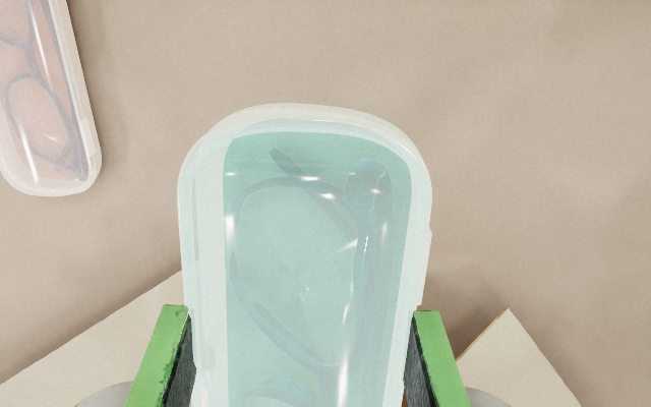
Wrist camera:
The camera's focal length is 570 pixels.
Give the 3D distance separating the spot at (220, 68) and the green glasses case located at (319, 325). 8.6 inches.
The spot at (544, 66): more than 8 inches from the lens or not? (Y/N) Y.
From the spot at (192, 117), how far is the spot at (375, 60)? 4.4 inches.
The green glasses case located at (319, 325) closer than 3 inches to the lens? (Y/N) N.
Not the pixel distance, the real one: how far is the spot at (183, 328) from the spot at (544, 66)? 9.1 inches.
